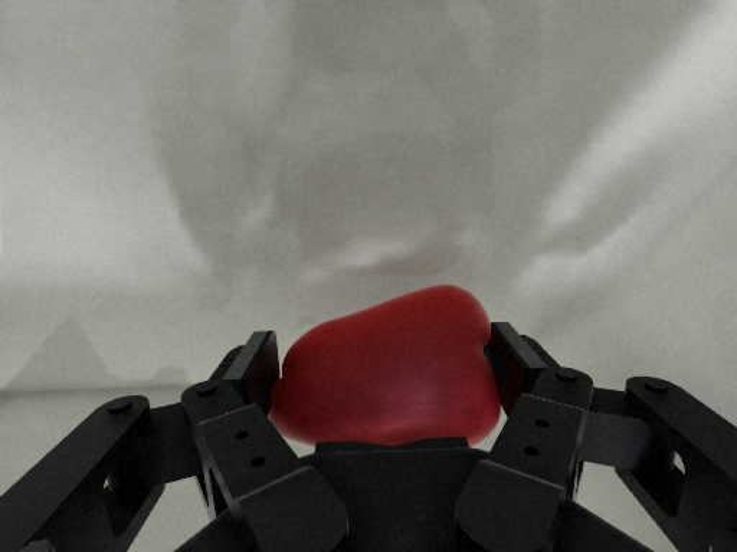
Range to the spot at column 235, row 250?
roughly 0.145 m
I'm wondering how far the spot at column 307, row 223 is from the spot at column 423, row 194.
roughly 0.039 m
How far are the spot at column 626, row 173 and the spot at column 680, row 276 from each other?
roughly 0.037 m
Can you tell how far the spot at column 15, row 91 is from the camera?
roughly 0.091 m
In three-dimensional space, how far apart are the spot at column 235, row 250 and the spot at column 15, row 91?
roughly 0.070 m
